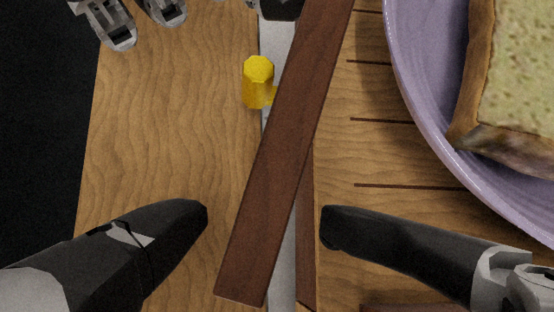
The rail at pixel column 247, row 247 is at a depth of 73 millimeters.
The distance of the surface at column 507, row 230 from the surface at column 219, row 23 is about 197 millimeters.
The range from the camera to the surface at column 341, row 178 is 135 millimeters.
